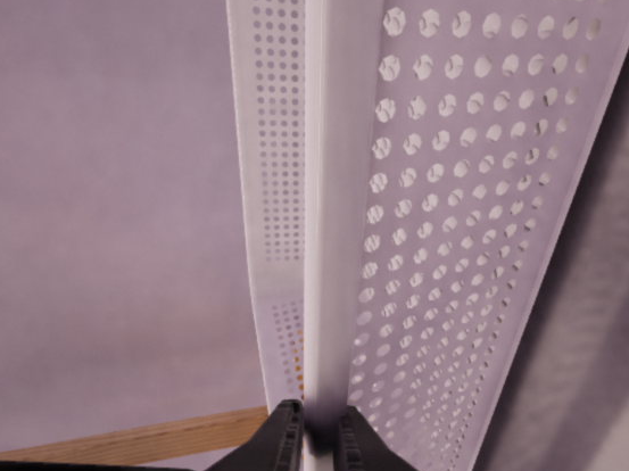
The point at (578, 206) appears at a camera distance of 0.154 m.
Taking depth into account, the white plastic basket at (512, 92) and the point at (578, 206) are 0.060 m apart.
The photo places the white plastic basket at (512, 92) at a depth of 0.112 m.
